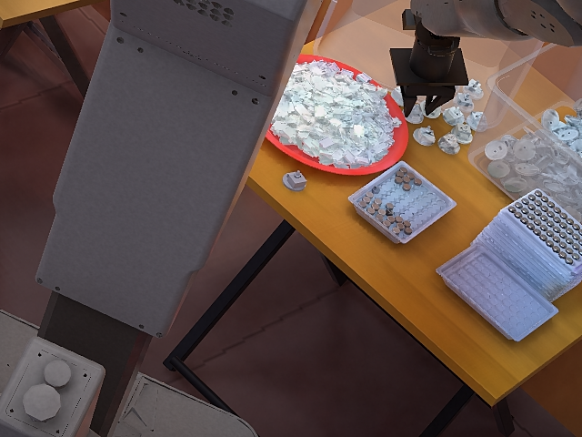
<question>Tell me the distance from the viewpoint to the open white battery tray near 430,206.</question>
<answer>9 ft.</answer>
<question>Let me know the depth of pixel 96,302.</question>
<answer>7 ft.</answer>
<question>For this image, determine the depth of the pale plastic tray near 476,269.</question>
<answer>8 ft.</answer>
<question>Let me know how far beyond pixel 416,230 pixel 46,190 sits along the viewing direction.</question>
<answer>2 ft.</answer>
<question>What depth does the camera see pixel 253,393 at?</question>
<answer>10 ft.</answer>
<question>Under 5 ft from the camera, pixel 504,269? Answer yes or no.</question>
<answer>No.</answer>
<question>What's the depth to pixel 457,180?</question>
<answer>9 ft.</answer>
